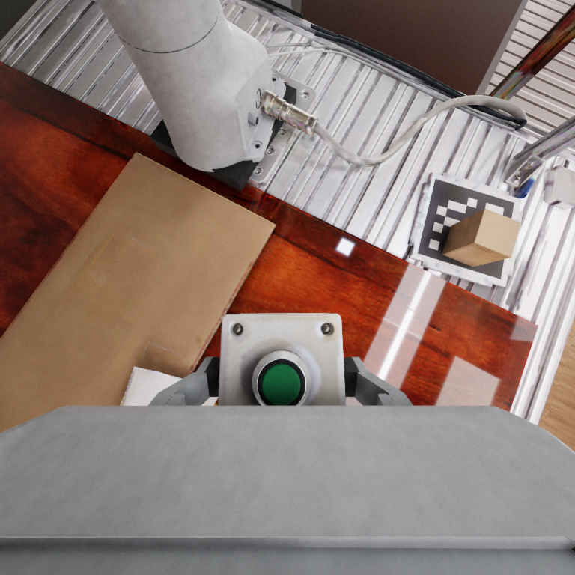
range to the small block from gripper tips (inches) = 13.9
